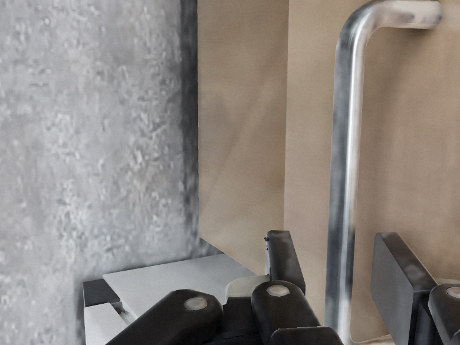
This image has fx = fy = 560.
Q: How far are the tips of the gripper jaws from the spot at pixel (x=361, y=148), in cm?
A: The Euclidean distance from the gripper fingertips to the spot at pixel (x=361, y=148) is 4.4 centimeters.
Q: Determine how far the end effector tips are from the spot at pixel (x=404, y=61). In cm, please.
A: From the fingertips, the distance to the spot at pixel (x=404, y=61) comes to 6.5 centimeters.
Q: Under 10 centimeters from my fingertips to the spot at pixel (x=431, y=63)?
A: yep
